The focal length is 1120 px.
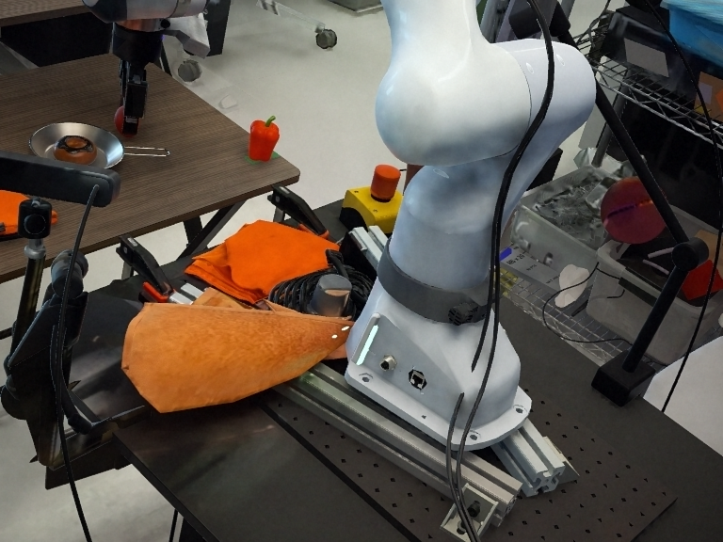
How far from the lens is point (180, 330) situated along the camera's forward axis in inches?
48.16

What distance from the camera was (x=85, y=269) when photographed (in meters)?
1.049

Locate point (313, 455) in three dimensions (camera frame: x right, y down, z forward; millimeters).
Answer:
(-53, 202, 1222)

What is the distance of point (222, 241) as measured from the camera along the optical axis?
2.807 meters

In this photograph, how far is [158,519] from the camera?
205.3cm

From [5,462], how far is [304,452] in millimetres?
1052

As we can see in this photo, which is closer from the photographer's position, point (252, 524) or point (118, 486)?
point (252, 524)

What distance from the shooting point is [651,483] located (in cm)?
129.2

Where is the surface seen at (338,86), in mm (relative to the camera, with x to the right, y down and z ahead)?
(-75, -601, 3642)

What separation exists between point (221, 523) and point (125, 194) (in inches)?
25.68

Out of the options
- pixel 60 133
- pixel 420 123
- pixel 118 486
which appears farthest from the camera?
pixel 118 486

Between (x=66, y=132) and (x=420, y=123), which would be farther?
(x=66, y=132)

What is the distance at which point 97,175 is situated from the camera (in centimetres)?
99.4

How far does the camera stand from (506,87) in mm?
1042

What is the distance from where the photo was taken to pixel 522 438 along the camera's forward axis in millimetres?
1240

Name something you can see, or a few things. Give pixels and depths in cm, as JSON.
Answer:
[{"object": "peach towel", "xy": [216, 367], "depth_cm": 120.7}, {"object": "red bell pepper", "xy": [259, 133], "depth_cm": 174.0}, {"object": "clamp", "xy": [143, 263], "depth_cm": 136.2}]

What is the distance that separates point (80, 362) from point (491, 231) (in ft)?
1.591

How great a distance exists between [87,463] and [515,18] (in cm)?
66.6
